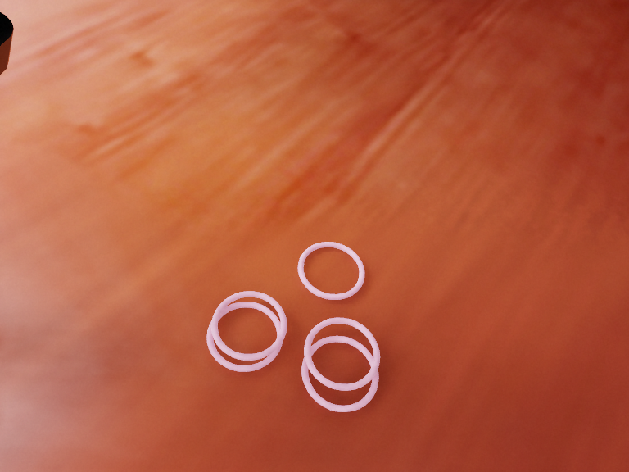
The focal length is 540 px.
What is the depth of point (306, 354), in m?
0.138
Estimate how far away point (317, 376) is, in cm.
13.4
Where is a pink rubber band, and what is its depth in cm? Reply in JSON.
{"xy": [312, 369], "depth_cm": 13.5}
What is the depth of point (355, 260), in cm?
16.2
